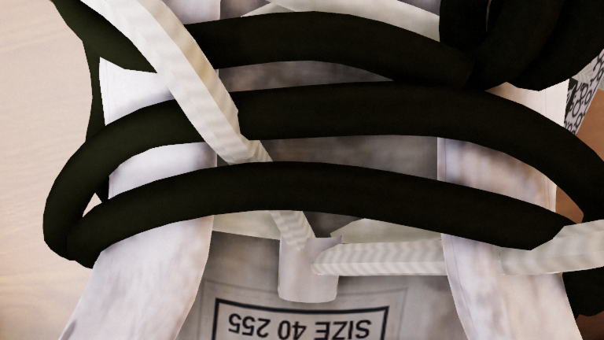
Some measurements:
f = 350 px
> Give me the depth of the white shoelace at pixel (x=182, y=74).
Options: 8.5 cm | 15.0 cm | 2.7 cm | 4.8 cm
2.7 cm
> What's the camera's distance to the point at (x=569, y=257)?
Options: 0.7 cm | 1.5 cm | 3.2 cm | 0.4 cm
3.2 cm
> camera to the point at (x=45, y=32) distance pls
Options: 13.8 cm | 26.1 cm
13.8 cm
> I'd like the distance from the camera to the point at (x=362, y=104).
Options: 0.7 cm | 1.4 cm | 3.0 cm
3.0 cm
